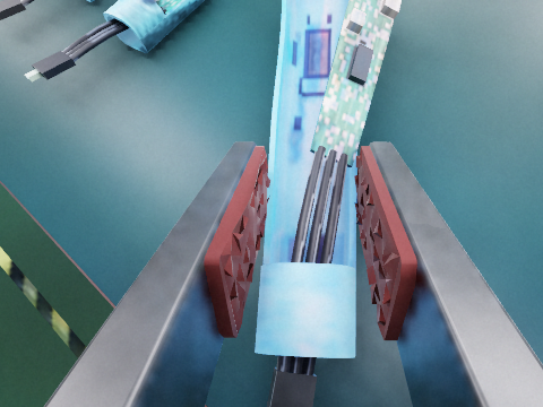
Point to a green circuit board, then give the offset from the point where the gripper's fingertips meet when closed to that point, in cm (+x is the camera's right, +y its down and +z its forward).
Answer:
(369, 35), offset (1.8, -4.2, 0.9)

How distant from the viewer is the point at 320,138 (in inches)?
2.82

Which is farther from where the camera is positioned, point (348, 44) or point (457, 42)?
point (457, 42)

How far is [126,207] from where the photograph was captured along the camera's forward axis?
118 millimetres

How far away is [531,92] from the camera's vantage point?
108 millimetres

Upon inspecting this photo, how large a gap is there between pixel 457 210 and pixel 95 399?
0.348ft

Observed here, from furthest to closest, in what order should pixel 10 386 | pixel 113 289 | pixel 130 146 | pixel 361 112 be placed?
pixel 10 386 > pixel 130 146 > pixel 113 289 > pixel 361 112

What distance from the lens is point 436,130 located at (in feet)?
0.355

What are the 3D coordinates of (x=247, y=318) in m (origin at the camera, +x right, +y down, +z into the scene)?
(-0.007, 0.036, 0.095)

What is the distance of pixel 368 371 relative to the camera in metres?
0.083

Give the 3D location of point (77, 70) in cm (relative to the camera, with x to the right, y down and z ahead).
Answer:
(-9.0, -6.3, 15.2)

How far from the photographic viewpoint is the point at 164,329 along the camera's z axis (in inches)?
1.17

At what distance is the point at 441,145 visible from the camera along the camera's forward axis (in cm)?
10.6

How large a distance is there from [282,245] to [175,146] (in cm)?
7.3

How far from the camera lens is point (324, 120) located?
2.87 inches

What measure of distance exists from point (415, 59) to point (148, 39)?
0.394ft

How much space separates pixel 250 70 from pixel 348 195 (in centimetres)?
8.8

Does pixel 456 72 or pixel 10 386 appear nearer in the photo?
pixel 456 72
